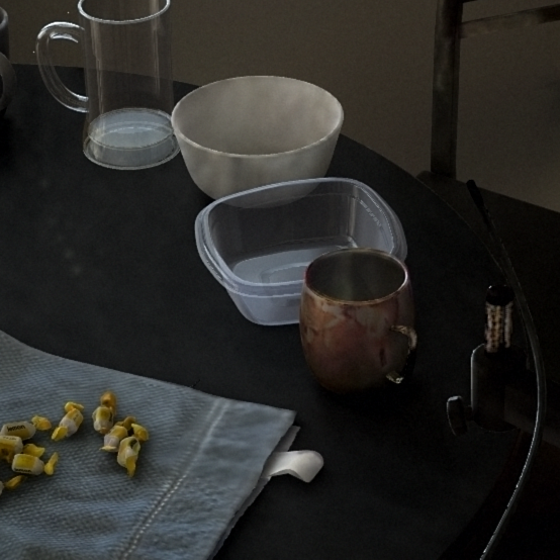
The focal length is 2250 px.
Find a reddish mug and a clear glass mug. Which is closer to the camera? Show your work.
Reddish mug: at (354, 356), depth: about 178.5 cm
Clear glass mug: at (120, 125), depth: about 212.9 cm
Comparison: 178.5 < 212.9
Answer: reddish mug
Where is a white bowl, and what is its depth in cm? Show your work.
Position in the image: (255, 131)
Endpoints: (180, 148), (343, 113)
Size in the image = sqrt((343 - 180)^2 + (148 - 113)^2) = 167 px
Physical size: about 15.7 cm
Depth = focal length * physical size / size in the image = 2250 * 15.7 / 167 = 211.5 cm
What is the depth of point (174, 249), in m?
2.025
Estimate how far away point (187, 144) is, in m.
2.039
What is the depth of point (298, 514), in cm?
169.5
